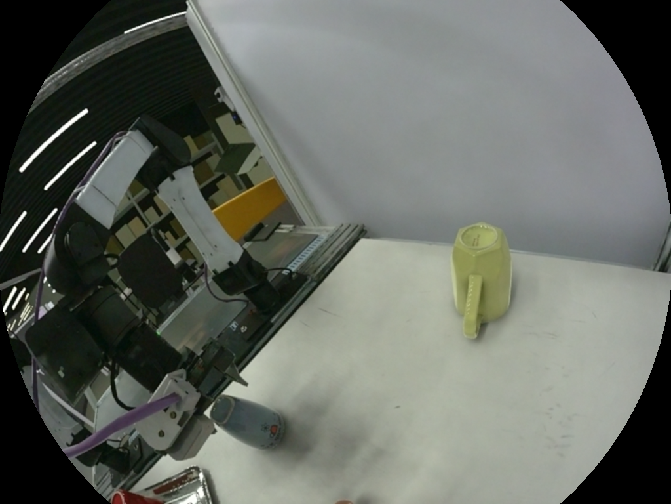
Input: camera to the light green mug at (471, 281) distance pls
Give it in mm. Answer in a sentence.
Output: It's about 223 millimeters away.
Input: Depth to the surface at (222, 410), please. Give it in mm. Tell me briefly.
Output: Somewhere near 216 millimeters.
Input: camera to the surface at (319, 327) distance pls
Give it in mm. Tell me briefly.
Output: Looks like 392 millimeters.
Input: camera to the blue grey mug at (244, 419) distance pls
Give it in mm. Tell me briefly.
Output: 215 millimeters.
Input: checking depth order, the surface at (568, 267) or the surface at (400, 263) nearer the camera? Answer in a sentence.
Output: I'd say the surface at (568, 267).
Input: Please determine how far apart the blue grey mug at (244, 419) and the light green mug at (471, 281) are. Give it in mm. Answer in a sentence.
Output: They're about 309 millimeters apart.
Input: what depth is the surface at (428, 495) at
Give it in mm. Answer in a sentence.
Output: Its depth is about 124 millimeters.
